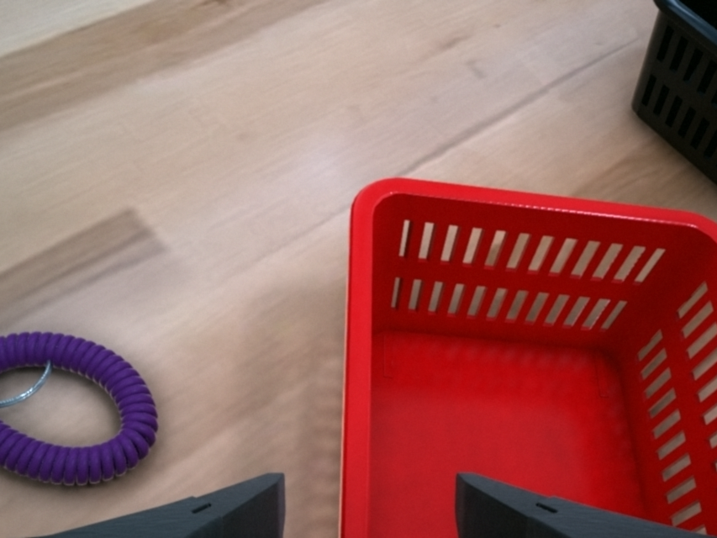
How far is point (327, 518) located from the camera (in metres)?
0.242

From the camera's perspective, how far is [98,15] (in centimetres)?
35.0

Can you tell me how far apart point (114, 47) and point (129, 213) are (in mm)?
86

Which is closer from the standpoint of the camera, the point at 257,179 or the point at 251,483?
the point at 251,483

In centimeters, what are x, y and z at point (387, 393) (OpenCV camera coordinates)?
(0.9, 3.9, 26.5)

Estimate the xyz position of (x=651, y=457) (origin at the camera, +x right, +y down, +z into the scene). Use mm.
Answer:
(90, 58, 259)

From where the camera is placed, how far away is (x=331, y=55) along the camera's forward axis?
1.174ft

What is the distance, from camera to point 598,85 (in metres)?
0.374

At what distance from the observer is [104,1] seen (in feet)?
1.167

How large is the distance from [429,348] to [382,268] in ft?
0.121

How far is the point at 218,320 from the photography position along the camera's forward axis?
10.80 inches

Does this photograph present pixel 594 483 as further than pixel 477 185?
No

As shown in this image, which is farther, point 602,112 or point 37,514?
point 602,112

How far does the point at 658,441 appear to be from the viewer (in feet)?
0.843

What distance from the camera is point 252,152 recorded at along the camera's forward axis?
0.319 meters

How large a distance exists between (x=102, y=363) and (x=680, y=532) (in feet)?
0.588

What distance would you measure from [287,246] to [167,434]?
80 millimetres
